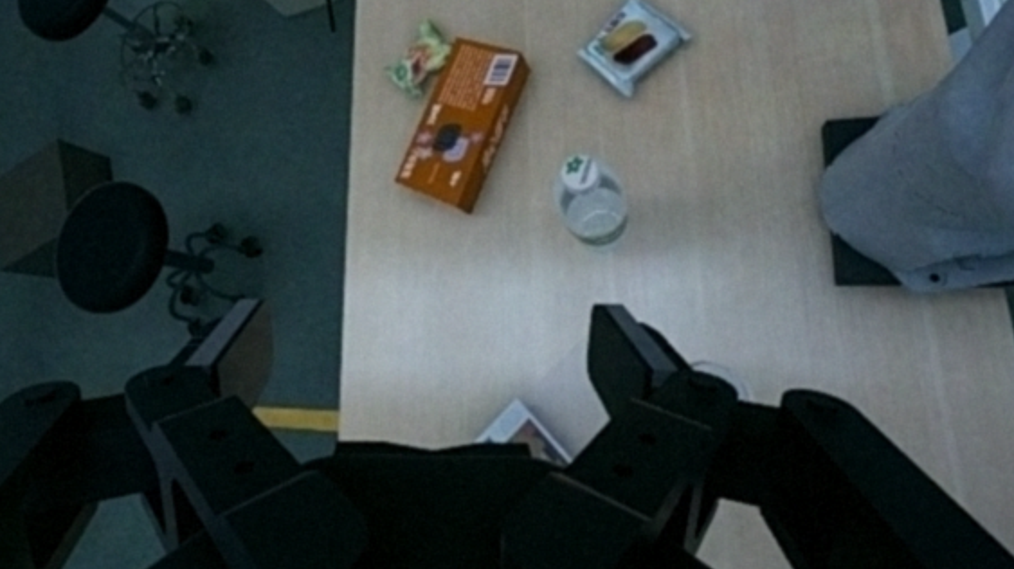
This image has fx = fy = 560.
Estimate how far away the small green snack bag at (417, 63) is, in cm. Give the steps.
Actual size ≈ 9.2 cm
Edges: (399, 85), (441, 35)
Size in pixels = sqrt((441 - 399)^2 + (85 - 35)^2) = 65 px
Depth = focal length * actual size / size in pixels = 560 * 9.2 / 65 = 79.3 cm
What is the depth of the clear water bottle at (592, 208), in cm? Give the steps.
Actual size ≈ 6.0 cm
Edges: (562, 218), (626, 197)
Size in pixels = sqrt((626 - 562)^2 + (218 - 197)^2) = 67 px
Depth = focal length * actual size / size in pixels = 560 * 6.0 / 67 = 50.1 cm
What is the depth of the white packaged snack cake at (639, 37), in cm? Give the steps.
Actual size ≈ 9.4 cm
Edges: (605, 77), (660, 14)
Size in pixels = sqrt((660 - 605)^2 + (77 - 14)^2) = 84 px
Depth = focal length * actual size / size in pixels = 560 * 9.4 / 84 = 62.7 cm
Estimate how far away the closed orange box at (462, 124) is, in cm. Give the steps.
Actual size ≈ 21.0 cm
Edges: (431, 199), (495, 46)
Size in pixels = sqrt((495 - 431)^2 + (199 - 46)^2) = 166 px
Depth = focal length * actual size / size in pixels = 560 * 21.0 / 166 = 70.8 cm
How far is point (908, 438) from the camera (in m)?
0.518
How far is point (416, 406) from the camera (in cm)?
69.6
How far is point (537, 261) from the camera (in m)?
0.679
